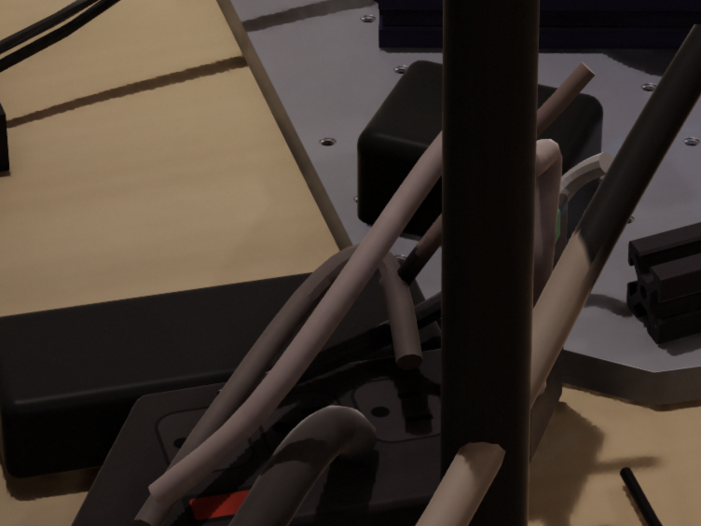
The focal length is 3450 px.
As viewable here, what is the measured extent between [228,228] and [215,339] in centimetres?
11.6

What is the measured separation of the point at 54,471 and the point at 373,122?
6.84 inches

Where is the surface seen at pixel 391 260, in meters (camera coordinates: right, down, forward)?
(0.012, -0.001, 1.031)

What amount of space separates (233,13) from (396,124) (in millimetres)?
160

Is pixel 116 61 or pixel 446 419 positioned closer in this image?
pixel 446 419

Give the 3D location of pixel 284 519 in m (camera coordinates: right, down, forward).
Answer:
(-0.018, 0.069, 0.931)

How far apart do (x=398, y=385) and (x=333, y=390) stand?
20 mm

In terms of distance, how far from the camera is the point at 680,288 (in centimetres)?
108.2

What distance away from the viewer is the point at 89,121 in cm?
123.8

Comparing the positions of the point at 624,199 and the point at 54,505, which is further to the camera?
the point at 54,505

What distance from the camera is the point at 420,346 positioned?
3.491ft

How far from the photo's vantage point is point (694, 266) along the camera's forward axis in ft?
3.56

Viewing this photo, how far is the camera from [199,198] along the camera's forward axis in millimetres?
1194

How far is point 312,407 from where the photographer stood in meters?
1.03

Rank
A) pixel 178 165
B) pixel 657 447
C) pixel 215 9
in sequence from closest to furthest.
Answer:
1. pixel 657 447
2. pixel 178 165
3. pixel 215 9

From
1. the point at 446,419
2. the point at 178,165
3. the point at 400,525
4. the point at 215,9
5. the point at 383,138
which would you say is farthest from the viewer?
the point at 215,9

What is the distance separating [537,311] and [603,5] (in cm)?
32.1

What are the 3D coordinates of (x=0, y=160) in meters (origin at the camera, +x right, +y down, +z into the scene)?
(-0.122, -0.036, 1.207)

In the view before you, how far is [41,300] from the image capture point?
1140 millimetres

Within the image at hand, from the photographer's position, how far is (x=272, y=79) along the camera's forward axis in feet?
4.06

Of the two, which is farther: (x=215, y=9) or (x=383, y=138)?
(x=215, y=9)

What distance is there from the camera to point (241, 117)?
1240 millimetres

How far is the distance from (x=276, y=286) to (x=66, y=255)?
0.10 m
